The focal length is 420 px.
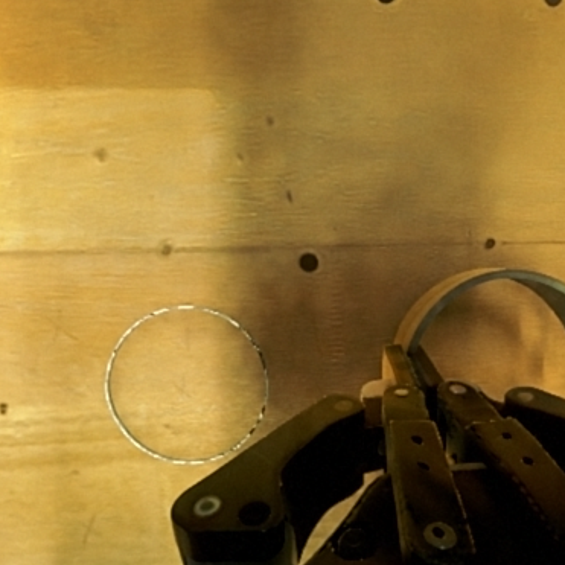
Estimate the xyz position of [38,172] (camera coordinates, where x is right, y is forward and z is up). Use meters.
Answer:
(-0.113, 0.222, 0.051)

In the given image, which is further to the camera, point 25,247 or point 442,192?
point 25,247

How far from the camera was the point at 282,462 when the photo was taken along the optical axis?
3.68 inches

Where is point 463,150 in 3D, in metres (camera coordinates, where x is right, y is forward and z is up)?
(0.090, 0.198, 0.064)

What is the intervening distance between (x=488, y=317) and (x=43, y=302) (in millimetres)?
220

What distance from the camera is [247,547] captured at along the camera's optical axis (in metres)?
0.077

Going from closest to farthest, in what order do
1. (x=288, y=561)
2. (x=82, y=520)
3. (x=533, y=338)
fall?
(x=288, y=561) < (x=533, y=338) < (x=82, y=520)

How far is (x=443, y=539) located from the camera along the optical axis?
0.208 ft

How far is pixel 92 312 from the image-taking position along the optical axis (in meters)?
0.219

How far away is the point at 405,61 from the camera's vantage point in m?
0.201

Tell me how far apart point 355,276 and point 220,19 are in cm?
13.7

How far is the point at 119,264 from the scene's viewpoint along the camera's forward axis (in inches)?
8.56

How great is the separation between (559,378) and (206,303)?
18.3cm

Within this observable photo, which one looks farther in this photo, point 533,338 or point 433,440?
point 533,338

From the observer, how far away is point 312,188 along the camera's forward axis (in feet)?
0.677

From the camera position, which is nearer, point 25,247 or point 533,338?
point 533,338

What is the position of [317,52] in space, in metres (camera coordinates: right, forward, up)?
(0.019, 0.206, 0.109)

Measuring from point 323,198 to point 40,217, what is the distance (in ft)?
0.449

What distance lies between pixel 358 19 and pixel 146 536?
10.91 inches

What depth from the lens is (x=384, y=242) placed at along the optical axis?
7.97 inches

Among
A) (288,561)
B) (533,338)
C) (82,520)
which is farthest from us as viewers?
(82,520)

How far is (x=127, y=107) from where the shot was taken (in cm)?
21.6

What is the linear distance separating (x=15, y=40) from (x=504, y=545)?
0.901ft
